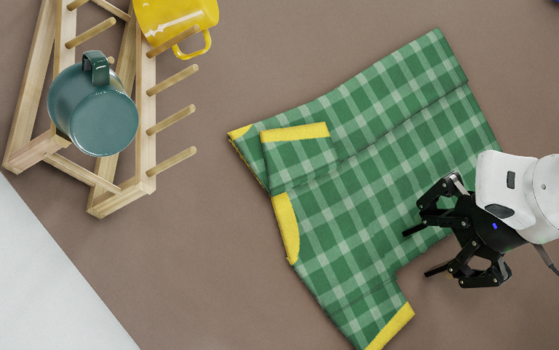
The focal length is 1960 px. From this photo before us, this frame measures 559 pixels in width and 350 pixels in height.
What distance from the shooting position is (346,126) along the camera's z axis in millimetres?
2278

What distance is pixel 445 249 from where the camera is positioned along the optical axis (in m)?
2.338

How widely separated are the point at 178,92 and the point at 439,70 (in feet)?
1.419

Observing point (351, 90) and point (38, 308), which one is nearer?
point (38, 308)

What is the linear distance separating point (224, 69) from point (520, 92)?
0.515 meters

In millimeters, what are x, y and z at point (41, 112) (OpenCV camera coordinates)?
(-241, -63, 1989)

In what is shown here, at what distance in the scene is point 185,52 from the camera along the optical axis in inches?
84.89

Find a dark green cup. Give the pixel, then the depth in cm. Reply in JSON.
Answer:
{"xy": [81, 89], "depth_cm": 181.4}

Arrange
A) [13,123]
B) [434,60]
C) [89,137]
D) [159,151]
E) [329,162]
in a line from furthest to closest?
1. [434,60]
2. [329,162]
3. [159,151]
4. [13,123]
5. [89,137]

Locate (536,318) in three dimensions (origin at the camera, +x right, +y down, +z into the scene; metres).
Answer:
(0.316, 0.176, 2.409)

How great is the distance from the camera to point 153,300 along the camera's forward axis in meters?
2.004

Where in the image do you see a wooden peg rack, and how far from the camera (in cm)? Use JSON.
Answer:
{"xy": [131, 57], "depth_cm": 208.4}

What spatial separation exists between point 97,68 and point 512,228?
1.866ft

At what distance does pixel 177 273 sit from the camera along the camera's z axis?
6.681 feet

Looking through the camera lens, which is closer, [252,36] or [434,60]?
[252,36]

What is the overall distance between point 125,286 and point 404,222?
438mm

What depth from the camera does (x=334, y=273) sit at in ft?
7.181

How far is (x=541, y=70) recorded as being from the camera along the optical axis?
2591 mm

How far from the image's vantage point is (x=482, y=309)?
2.347 m
